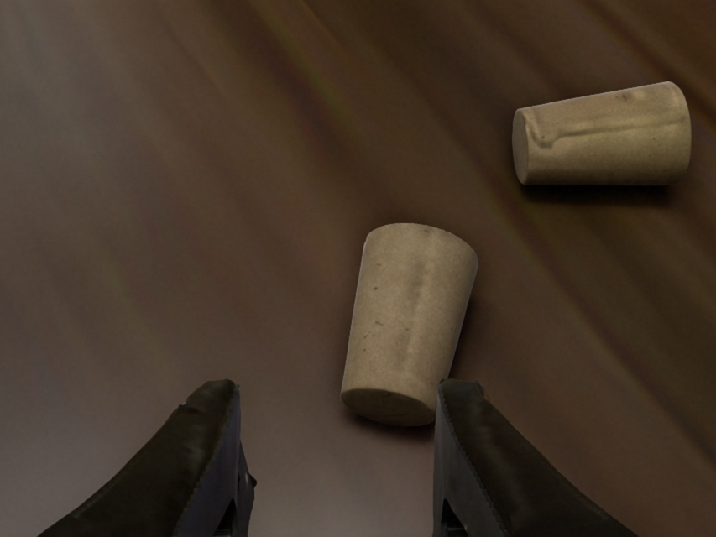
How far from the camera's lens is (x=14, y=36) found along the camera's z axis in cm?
20.5

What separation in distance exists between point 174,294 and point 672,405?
9.3cm

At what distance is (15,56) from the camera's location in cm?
20.2

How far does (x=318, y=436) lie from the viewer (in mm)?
159

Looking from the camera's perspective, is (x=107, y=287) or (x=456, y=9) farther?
(x=456, y=9)

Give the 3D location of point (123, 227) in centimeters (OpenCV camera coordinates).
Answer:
(-4.6, -0.8, 18.0)

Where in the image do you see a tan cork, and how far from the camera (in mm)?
[395,284], 155 mm

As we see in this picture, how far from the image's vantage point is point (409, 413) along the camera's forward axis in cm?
15.4

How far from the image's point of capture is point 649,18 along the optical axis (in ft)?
0.725

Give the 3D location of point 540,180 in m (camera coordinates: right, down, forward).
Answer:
(0.036, -0.017, 0.185)

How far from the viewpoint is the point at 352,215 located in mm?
185

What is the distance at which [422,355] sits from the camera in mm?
151

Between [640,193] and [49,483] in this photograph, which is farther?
[640,193]

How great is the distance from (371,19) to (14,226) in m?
0.093

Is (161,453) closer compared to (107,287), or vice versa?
(161,453)

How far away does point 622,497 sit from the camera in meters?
0.157
